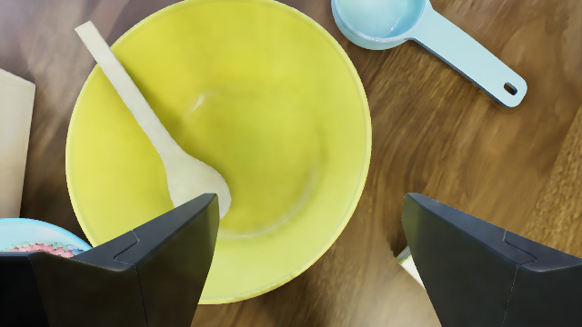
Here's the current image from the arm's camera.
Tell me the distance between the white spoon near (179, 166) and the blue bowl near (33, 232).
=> Roughly 93 millimetres
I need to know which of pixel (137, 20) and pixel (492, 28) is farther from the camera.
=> Pixel (137, 20)
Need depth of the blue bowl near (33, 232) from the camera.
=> Roughly 225 millimetres
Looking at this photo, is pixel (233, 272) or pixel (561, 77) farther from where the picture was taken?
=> Pixel (561, 77)
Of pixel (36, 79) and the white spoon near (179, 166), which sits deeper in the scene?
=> Pixel (36, 79)
